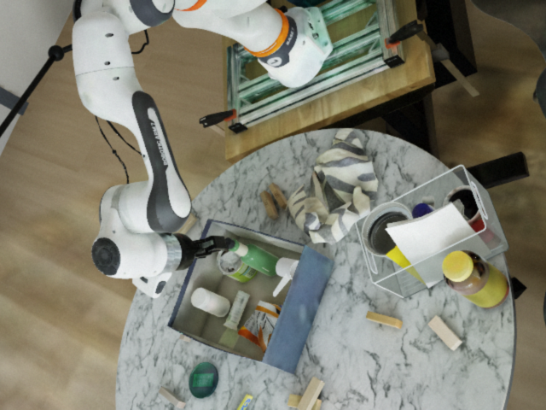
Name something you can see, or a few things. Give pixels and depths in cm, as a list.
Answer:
- white slab [405,233]: 166.1 cm
- yellow lidded container [494,291]: 167.6 cm
- green round lid [205,377]: 208.1 cm
- striped cloth [337,200]: 201.7 cm

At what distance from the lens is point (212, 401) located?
2.050 metres

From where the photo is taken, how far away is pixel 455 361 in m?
1.737

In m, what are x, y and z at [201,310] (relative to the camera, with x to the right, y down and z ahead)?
(-0.170, 0.251, 2.131)

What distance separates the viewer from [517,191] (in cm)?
262.8

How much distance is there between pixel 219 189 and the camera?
2.283 m

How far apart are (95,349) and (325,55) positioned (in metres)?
1.748

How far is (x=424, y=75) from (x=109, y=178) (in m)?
1.991

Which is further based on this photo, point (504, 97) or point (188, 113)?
point (188, 113)

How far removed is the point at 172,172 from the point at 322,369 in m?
0.573

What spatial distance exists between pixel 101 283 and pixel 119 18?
6.657 feet

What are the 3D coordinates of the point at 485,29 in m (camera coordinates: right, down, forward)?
(0.688, -0.567, 2.902)

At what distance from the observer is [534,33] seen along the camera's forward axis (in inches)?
86.92

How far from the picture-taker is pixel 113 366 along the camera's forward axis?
3.342m

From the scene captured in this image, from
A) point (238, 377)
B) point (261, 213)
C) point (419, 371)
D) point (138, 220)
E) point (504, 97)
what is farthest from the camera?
point (504, 97)

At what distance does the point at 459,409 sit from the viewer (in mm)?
1698

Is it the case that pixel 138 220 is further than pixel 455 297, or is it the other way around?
pixel 455 297

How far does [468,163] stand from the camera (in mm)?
2759
